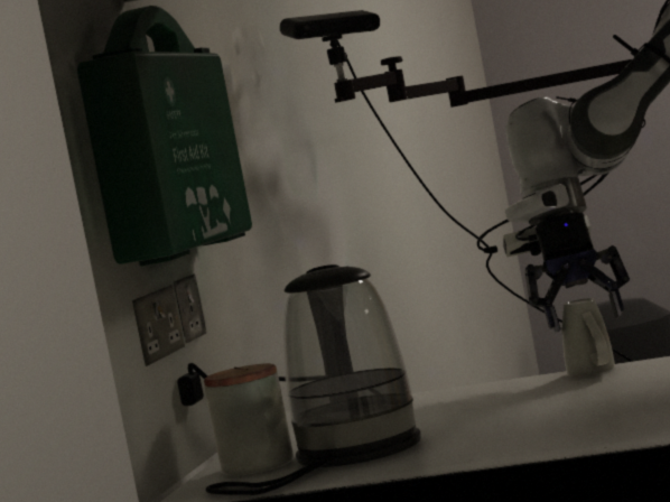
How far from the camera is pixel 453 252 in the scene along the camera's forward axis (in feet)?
13.54

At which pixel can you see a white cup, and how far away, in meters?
(585, 343), 2.323 meters

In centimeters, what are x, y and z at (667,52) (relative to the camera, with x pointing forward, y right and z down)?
(233.3, 47.9, -28.6)

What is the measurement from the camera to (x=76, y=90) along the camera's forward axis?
6.541ft

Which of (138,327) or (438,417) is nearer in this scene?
(138,327)

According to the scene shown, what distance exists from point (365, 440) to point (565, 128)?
0.64 m

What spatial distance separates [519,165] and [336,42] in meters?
0.44

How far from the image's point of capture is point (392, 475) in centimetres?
191.5

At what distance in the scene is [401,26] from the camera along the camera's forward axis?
397.1 cm

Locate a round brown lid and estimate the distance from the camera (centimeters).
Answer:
[261, 370], 209.0 centimeters

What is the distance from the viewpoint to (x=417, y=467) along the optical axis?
1932 mm

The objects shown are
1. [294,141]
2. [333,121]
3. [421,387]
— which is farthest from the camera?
[421,387]

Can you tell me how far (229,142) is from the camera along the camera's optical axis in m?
2.27

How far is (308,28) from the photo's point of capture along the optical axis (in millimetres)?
2618

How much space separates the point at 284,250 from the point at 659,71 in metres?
0.72

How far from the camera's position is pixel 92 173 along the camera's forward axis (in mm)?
1998

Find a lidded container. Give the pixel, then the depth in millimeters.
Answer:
[267,446], 2081 millimeters

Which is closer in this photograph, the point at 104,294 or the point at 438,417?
the point at 104,294

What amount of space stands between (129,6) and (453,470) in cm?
79.4

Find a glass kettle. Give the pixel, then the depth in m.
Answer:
(352, 372), 2.016 m

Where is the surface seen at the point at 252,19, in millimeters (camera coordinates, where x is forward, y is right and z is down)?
(2764, -140, -395)
